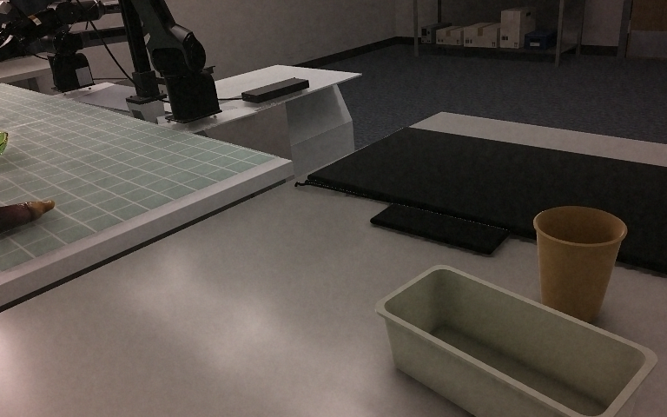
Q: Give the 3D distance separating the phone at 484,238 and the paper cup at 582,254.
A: 18.8 cm
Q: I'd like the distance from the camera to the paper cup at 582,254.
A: 48.0 cm
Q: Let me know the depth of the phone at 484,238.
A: 66.5 cm
